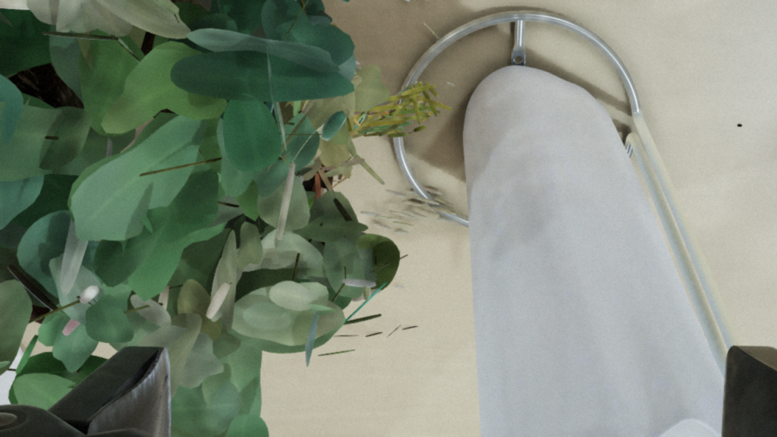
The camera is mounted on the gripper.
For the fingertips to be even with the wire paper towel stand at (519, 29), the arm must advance 0.318 m.
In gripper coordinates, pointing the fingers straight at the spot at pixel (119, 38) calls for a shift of 0.083 m left and 0.065 m up.
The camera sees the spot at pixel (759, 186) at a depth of 0.503 m.
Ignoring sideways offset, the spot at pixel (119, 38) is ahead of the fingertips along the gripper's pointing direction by 0.107 m.
